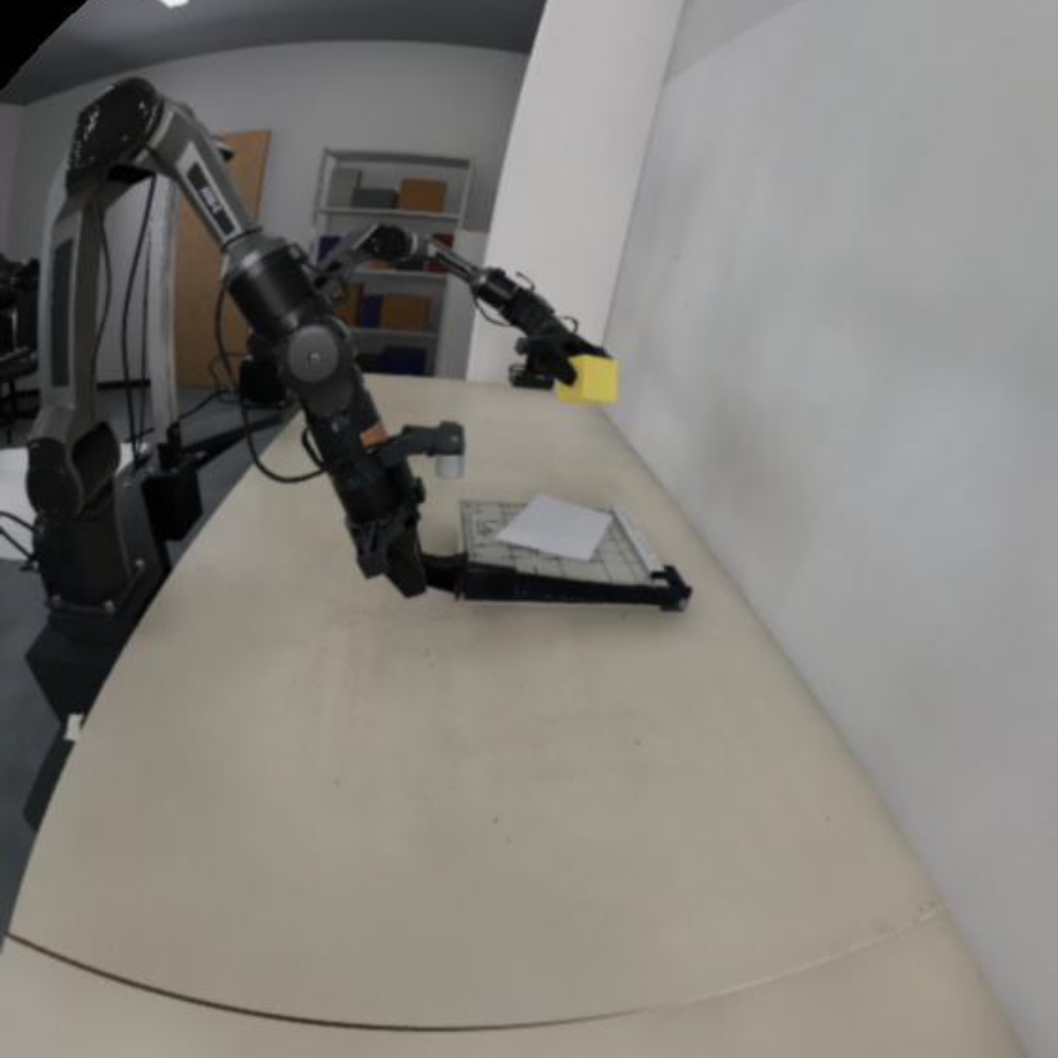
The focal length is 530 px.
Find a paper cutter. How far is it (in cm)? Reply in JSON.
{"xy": [611, 562], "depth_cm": 59.2}
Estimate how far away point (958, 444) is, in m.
0.354
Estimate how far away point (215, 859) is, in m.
0.244
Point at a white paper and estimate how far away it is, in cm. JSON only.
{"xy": [536, 525], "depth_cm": 62.3}
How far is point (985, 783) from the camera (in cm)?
31.0
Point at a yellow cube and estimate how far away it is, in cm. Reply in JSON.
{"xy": [596, 378], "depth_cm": 68.9}
